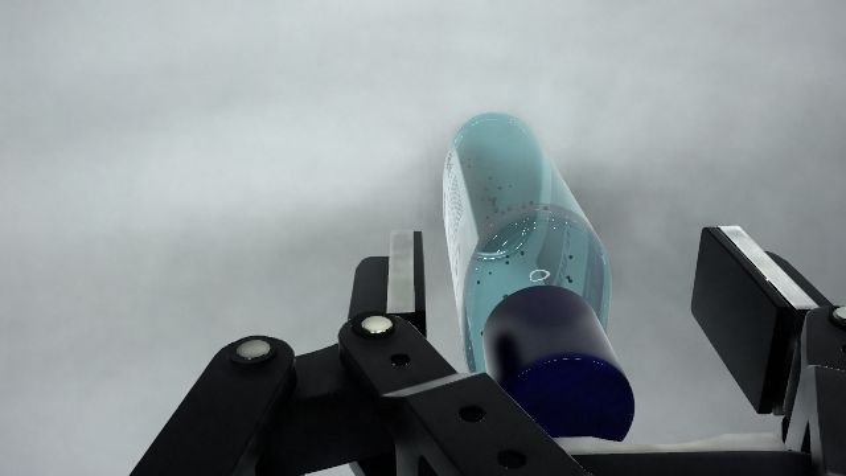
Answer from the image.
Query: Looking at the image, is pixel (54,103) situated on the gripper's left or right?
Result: left
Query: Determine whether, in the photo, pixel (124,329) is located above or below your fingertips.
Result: below
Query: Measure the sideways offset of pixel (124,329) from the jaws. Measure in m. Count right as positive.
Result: -0.127
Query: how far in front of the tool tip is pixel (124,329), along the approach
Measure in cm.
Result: 6.7
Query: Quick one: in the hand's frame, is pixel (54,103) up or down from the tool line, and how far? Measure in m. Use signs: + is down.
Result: -0.020
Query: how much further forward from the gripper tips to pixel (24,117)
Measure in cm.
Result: 6.8
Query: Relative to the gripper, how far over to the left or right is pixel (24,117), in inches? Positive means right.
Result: -5.7
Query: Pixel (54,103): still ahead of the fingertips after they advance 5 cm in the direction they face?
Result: yes
